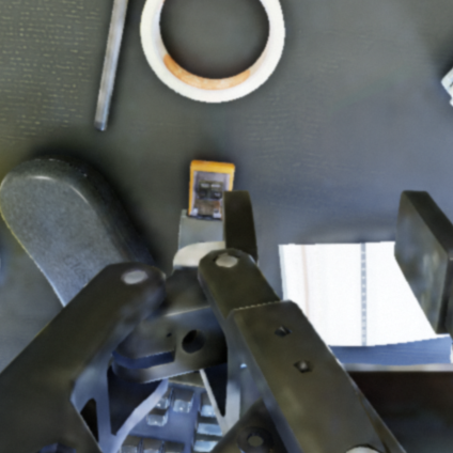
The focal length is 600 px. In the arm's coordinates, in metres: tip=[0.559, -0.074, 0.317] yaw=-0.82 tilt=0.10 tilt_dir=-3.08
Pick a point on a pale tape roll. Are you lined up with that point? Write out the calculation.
Pale tape roll: at (189, 82)
Going straight down, the gripper lands at: (285, 25)
Error right in the picture ≈ -0.064 m
Error up in the picture ≈ -0.036 m
Picture right, in the arm's axes = (cos(yaw), sin(yaw)) = (cos(-0.82), sin(-0.82)) = (0.682, -0.731)
Picture up, in the arm's axes = (-sin(yaw), cos(yaw)) = (0.731, 0.682)
Move = error right · picture right + error up · picture up = -0.064 · (0.682, -0.731) + (-0.036) · (0.731, 0.682) = (-0.070, 0.022) m
Target = tip + move = (0.559, -0.074) + (-0.070, 0.022) = (0.489, -0.052) m
Length of the move = √((-0.070)² + 0.022²) = 0.073 m
Lined up (within 0.02 m)? 0.073 ≥ 0.02, so no
